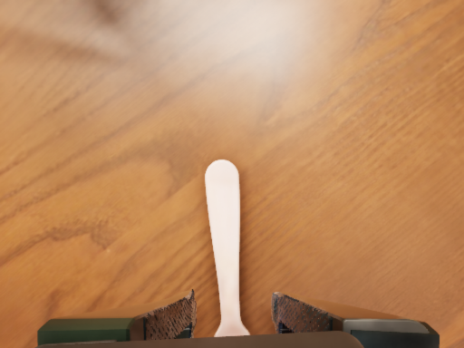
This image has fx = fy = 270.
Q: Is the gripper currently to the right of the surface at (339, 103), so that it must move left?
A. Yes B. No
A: B.
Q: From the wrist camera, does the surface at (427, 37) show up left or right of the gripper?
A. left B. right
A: B.
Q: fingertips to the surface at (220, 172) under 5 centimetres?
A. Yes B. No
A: B.
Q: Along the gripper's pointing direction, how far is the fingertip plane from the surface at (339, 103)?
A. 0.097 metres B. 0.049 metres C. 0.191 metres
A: B.
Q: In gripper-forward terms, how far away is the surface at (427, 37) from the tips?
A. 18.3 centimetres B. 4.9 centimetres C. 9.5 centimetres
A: B.
